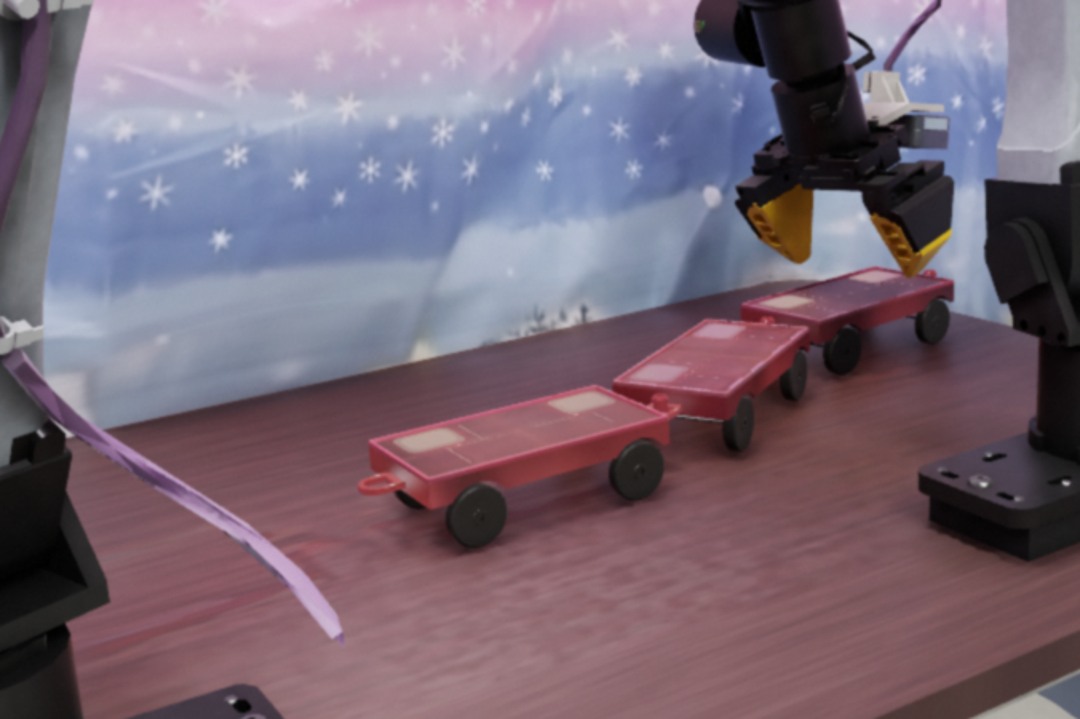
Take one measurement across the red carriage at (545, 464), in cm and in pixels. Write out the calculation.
Actual size: about 15.3 cm
Opposite edges: (398, 500), (669, 434)
Size in the image = sqrt((669 - 398)^2 + (500 - 434)^2) = 279 px
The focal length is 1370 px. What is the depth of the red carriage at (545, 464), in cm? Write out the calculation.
Distance from the camera = focal length * actual size / size in the image = 1370 * 15.3 / 279 = 75.1 cm
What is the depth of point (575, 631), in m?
0.61
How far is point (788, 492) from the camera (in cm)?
74.9
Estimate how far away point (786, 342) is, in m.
0.88
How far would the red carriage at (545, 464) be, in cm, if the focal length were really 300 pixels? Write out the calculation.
Distance from the camera = focal length * actual size / size in the image = 300 * 15.3 / 279 = 16.5 cm
